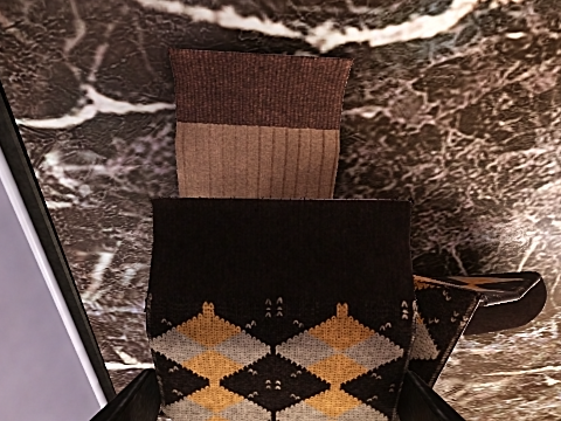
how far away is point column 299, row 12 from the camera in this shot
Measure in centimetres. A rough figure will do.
12cm

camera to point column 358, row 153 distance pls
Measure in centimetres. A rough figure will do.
14cm

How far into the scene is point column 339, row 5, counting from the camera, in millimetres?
118mm

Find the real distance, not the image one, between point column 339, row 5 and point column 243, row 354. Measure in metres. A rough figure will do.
0.13m

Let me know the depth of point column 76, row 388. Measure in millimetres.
223mm

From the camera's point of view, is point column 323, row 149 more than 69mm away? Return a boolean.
true

